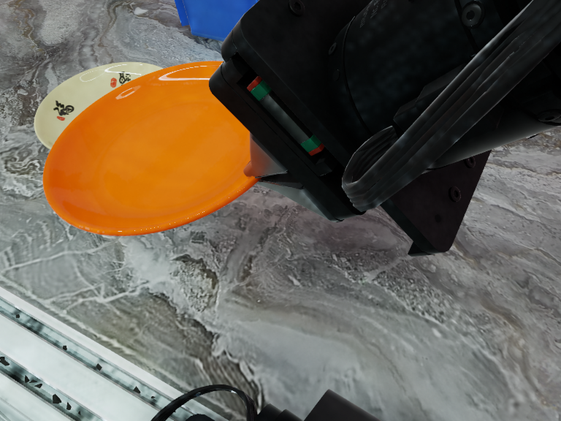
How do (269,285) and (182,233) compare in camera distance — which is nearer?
(269,285)

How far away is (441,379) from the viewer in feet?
0.892

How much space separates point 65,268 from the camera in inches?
13.11

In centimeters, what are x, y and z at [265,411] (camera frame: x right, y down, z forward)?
(-0.5, 6.9, 14.2)

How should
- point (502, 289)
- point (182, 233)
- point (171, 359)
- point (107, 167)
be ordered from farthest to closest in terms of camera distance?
point (182, 233)
point (502, 289)
point (171, 359)
point (107, 167)

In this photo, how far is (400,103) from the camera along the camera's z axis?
108 mm

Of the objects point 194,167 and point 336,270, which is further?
point 336,270

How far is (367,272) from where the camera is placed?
32.1 cm

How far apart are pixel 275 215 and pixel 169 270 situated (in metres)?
0.099

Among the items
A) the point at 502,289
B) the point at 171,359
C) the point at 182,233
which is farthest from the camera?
the point at 182,233

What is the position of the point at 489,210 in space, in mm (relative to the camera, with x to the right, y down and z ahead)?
(179, 0, 353)

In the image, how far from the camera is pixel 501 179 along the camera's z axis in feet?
1.222

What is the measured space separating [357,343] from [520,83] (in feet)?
0.750

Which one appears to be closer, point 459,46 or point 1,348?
point 459,46

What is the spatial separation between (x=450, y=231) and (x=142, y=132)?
0.208 metres

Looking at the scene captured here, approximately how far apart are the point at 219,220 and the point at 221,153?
12.0 centimetres

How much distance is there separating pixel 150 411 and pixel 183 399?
0.048 meters

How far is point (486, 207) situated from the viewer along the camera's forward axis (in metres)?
0.354

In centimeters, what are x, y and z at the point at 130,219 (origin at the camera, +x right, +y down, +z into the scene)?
(-8.0, 0.5, 22.0)

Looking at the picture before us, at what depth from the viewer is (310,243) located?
340mm

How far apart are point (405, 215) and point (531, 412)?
210 mm

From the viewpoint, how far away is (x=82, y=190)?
0.242 metres

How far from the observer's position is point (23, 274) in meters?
0.331
